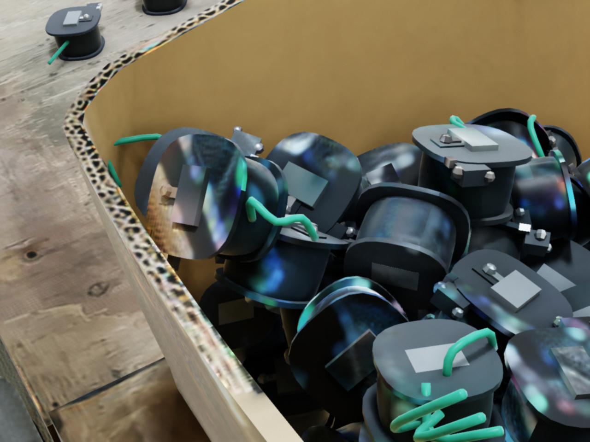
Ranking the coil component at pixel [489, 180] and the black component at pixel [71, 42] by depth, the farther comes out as the black component.
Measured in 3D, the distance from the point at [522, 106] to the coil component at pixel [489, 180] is 5.9 inches.
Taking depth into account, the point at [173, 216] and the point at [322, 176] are 2.3 inches apart.
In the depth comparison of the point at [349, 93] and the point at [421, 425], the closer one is the point at [421, 425].
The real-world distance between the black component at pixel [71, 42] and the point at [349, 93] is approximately 12.4 inches.
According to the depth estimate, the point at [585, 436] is 9.8 inches from the camera.
